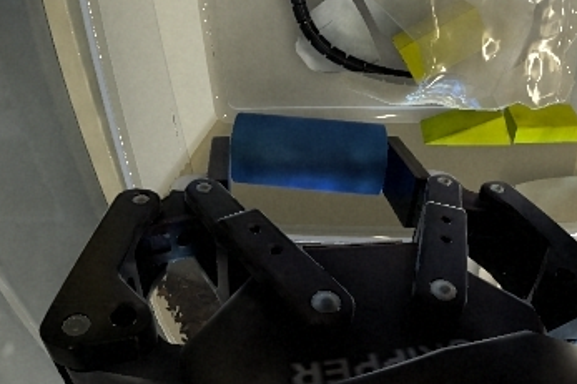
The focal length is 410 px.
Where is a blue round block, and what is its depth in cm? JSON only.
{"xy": [331, 167], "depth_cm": 14.9}
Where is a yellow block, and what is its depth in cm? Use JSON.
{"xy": [479, 127], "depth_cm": 24.9}
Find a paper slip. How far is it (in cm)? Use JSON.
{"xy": [346, 35], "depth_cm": 26.8}
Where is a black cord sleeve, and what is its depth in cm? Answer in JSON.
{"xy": [355, 62], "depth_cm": 27.0}
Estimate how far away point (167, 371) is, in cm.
7.1
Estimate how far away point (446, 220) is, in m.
0.100
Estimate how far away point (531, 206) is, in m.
0.110
